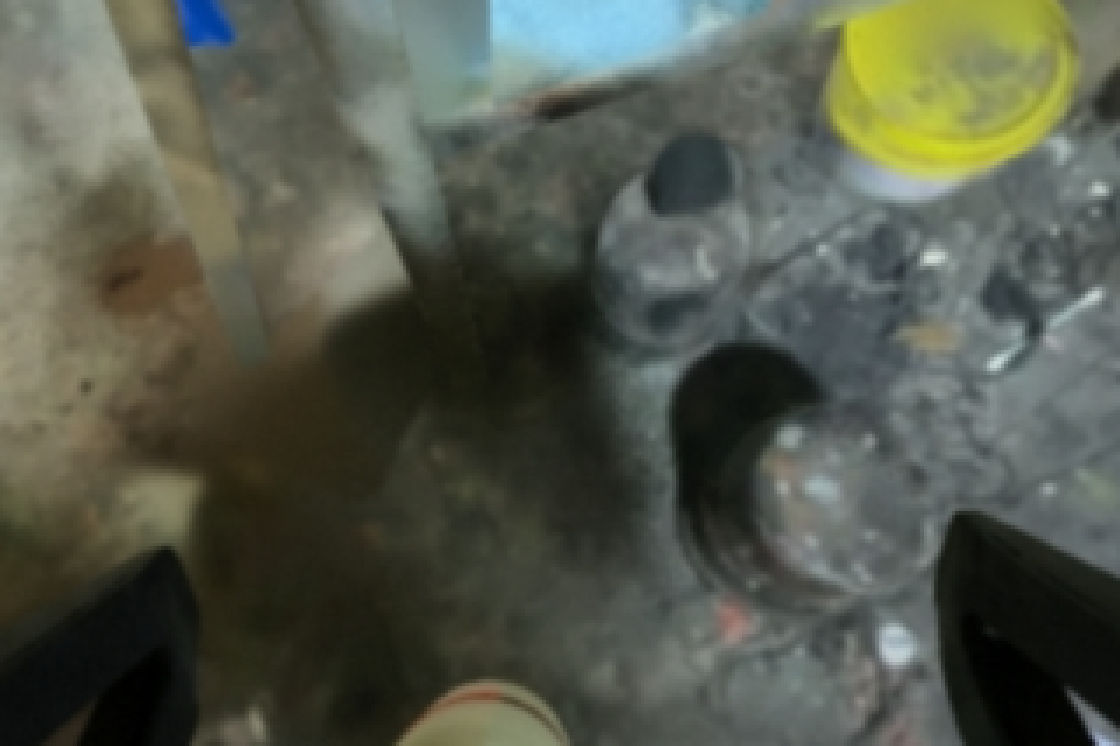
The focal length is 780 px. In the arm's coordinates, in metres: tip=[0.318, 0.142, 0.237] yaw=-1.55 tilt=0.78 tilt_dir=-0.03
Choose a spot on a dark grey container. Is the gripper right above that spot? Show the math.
Dark grey container: at (841, 488)
Spot straight below the gripper: (540, 580)
Gap right in the image ≈ 0.111 m
Gap up in the image ≈ 0.028 m
Image right, in the arm's axes = (cos(yaw), sin(yaw)) = (cos(-1.55), sin(-1.55)) = (0.021, -1.000)
Image up, in the arm's axes = (-sin(yaw), cos(yaw)) = (1.000, 0.021)
Move = gap right · image right + gap up · image up = 0.111 · (0.021, -1.000) + 0.028 · (1.000, 0.021) = (0.030, -0.110) m
Target = tip + move = (0.318, 0.142) + (0.030, -0.110) = (0.348, 0.032) m
Distance to move = √(0.030² + (-0.110)²) = 0.114 m
Lined up (within 0.02 m)? 0.114 ≥ 0.02, so no
